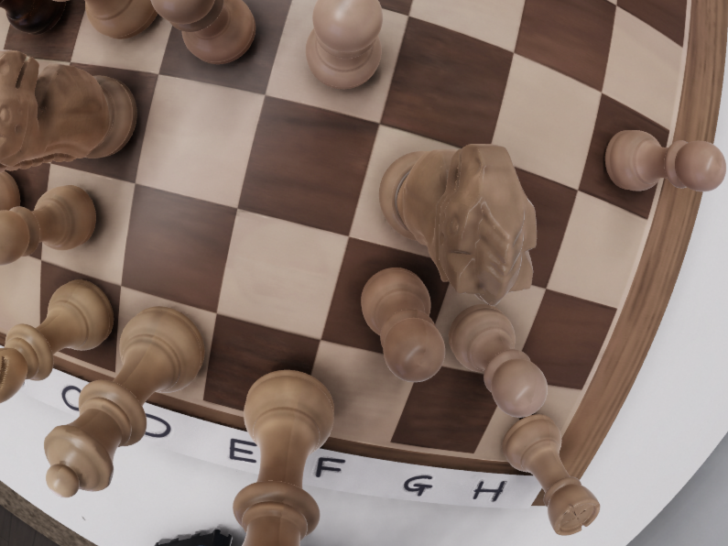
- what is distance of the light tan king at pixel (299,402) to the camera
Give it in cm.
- ~13.5 centimetres
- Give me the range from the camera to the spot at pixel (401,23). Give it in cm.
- ~12.9 centimetres
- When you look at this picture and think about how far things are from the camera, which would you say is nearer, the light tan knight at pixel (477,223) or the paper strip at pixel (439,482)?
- the light tan knight
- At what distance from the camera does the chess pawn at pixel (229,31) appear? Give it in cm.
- ~11.2 centimetres
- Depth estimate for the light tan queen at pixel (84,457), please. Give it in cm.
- ~8.1 centimetres
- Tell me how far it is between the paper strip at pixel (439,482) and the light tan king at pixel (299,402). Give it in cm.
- ~8.8 centimetres
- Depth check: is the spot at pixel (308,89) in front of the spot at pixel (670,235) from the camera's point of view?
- yes
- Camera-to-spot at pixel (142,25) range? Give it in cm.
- ~11.7 centimetres
